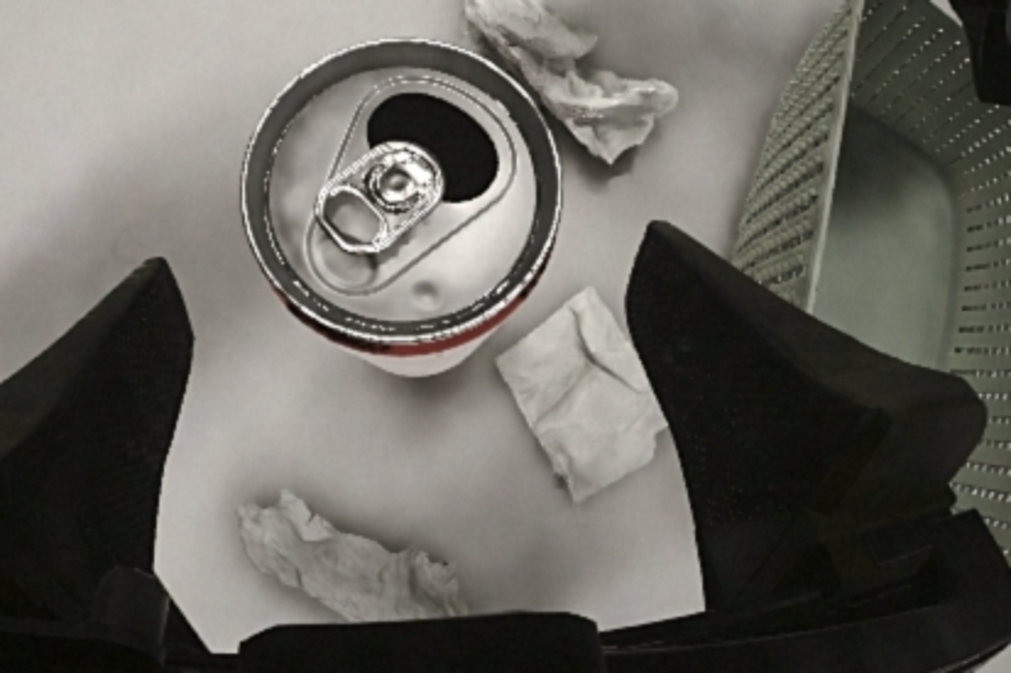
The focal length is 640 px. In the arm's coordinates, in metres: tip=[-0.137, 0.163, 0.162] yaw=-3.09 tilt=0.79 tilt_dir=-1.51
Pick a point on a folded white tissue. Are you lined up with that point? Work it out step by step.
Folded white tissue: pixel (571, 412)
Where the gripper would land if lowered straight down: (417, 333)
Gap right in the image ≈ 0.055 m
Gap up in the image ≈ -0.034 m
Image right, in the arm's axes = (cos(yaw), sin(yaw)) = (cos(-3.09), sin(-3.09)) = (-0.999, -0.052)
Image up, in the arm's axes = (-sin(yaw), cos(yaw)) = (0.052, -0.999)
Move = gap right * image right + gap up * image up = 0.055 * (-0.999, -0.052) + (-0.034) * (0.052, -0.999) = (-0.057, 0.031) m
New position = tip + move = (-0.137, 0.163) + (-0.057, 0.031) = (-0.194, 0.194) m
Length of the move = sqrt((-0.057)^2 + 0.031^2) = 0.065 m
Lined up (within 0.02 m)? 0.065 >= 0.02, so no
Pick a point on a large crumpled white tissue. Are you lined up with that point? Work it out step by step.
Large crumpled white tissue: pixel (343, 564)
Where the gripper would land if lowered straight down: (417, 333)
Gap right in the image ≈ -0.033 m
Gap up in the image ≈ -0.083 m
Image right, in the arm's axes = (cos(yaw), sin(yaw)) = (cos(-3.09), sin(-3.09)) = (-0.999, -0.052)
Image up, in the arm's axes = (-sin(yaw), cos(yaw)) = (0.052, -0.999)
Move = gap right * image right + gap up * image up = -0.033 * (-0.999, -0.052) + (-0.083) * (0.052, -0.999) = (0.029, 0.085) m
New position = tip + move = (-0.137, 0.163) + (0.029, 0.085) = (-0.108, 0.248) m
Length of the move = sqrt(0.029^2 + 0.085^2) = 0.090 m
Lined up (within 0.02 m)? 0.090 >= 0.02, so no
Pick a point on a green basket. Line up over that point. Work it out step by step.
Green basket: pixel (860, 204)
Where the gripper would land if lowered straight down: (417, 333)
Gap right in the image ≈ 0.210 m
Gap up in the image ≈ 0.042 m
Image right, in the arm's axes = (cos(yaw), sin(yaw)) = (cos(-3.09), sin(-3.09)) = (-0.999, -0.052)
Image up, in the arm's axes = (-sin(yaw), cos(yaw)) = (0.052, -0.999)
Move = gap right * image right + gap up * image up = 0.210 * (-0.999, -0.052) + 0.042 * (0.052, -0.999) = (-0.208, -0.053) m
New position = tip + move = (-0.137, 0.163) + (-0.208, -0.053) = (-0.345, 0.110) m
Length of the move = sqrt((-0.208)^2 + (-0.053)^2) = 0.215 m
Lined up already (within 0.02 m)? 0.215 >= 0.02, so no
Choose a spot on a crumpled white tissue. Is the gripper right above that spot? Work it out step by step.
Crumpled white tissue: pixel (507, 30)
Where the gripper would land if lowered straight down: (417, 333)
Gap right in the image ≈ 0.044 m
Gap up in the image ≈ 0.116 m
Image right, in the arm's axes = (cos(yaw), sin(yaw)) = (cos(-3.09), sin(-3.09)) = (-0.999, -0.052)
Image up, in the arm's axes = (-sin(yaw), cos(yaw)) = (0.052, -0.999)
Move = gap right * image right + gap up * image up = 0.044 * (-0.999, -0.052) + 0.116 * (0.052, -0.999) = (-0.038, -0.118) m
New position = tip + move = (-0.137, 0.163) + (-0.038, -0.118) = (-0.175, 0.045) m
Length of the move = sqrt((-0.038)^2 + (-0.118)^2) = 0.124 m
Lined up (within 0.02 m)? 0.124 >= 0.02, so no
